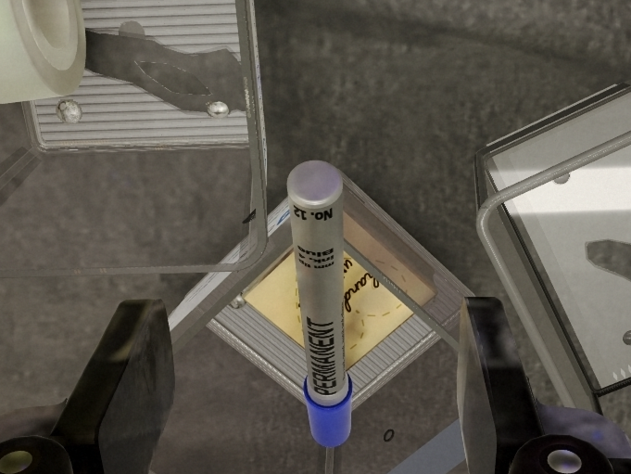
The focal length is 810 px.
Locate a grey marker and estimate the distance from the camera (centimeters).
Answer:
[323, 288], 21.1 centimeters

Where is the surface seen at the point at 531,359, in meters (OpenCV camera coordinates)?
(0.087, 0.049, 0.319)

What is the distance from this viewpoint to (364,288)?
0.28m

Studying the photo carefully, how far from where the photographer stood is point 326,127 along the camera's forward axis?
0.911 ft

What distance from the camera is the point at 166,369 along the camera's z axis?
14.2 cm

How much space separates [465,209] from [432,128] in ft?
0.11

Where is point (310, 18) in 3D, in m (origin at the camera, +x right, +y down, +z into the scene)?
(-0.001, -0.072, 0.265)

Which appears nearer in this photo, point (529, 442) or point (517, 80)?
point (529, 442)

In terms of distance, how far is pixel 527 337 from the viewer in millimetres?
315

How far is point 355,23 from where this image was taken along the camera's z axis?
0.26 metres

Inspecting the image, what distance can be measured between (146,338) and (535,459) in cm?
6.6

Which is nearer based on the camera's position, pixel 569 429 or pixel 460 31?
pixel 569 429

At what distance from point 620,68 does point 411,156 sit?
76 millimetres

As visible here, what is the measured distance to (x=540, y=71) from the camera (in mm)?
270

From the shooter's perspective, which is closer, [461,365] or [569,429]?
[569,429]

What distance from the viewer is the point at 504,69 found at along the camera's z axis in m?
0.27

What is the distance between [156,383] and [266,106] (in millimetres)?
156

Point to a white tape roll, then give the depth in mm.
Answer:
(29,53), 223 mm

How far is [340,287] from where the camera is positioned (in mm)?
216
